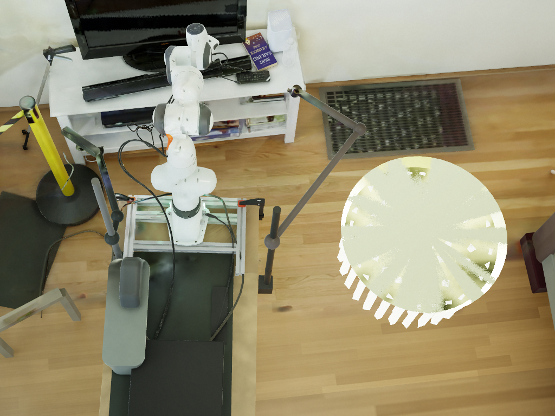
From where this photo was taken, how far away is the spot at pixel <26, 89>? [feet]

15 feet, roughly.

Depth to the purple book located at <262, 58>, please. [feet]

The depth is 14 feet.

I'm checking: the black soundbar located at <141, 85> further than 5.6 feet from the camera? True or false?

True.

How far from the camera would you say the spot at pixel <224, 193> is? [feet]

Around 15 feet.

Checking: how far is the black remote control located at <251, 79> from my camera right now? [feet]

That's 13 feet.

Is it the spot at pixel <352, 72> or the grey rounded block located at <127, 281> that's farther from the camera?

Probably the spot at pixel <352, 72>.

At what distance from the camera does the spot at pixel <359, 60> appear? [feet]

Depth: 15 feet.

